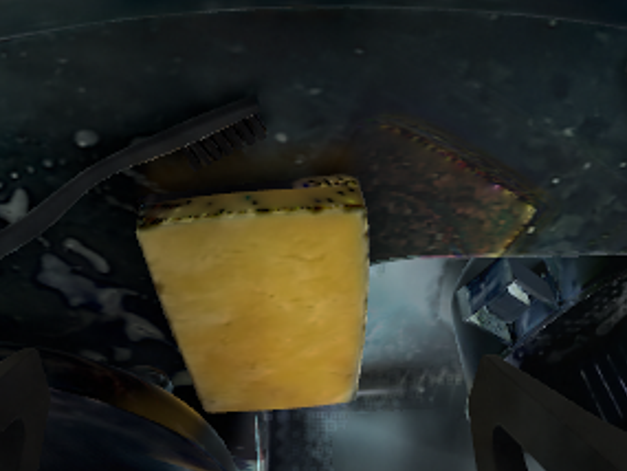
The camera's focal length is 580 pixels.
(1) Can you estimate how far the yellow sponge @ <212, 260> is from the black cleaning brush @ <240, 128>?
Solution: Approximately 4.7 cm
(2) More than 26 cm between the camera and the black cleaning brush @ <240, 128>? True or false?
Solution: False
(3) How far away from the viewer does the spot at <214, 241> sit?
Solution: Approximately 18.9 cm
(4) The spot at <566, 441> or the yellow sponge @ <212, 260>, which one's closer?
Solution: The spot at <566, 441>
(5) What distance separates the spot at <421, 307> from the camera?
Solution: Approximately 47.9 cm
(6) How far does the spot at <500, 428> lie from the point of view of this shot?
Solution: Approximately 10.3 cm
